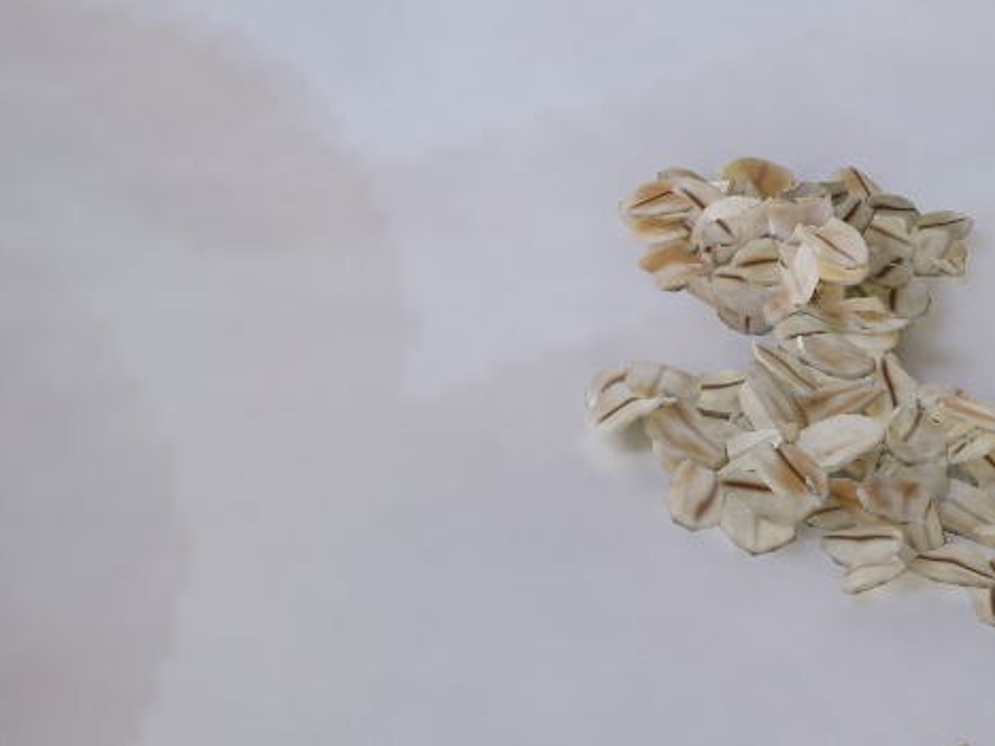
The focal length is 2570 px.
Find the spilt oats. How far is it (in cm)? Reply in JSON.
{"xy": [815, 262], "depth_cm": 26.5}
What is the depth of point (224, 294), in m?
0.258
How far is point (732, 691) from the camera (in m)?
0.224
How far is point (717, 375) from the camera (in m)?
0.255
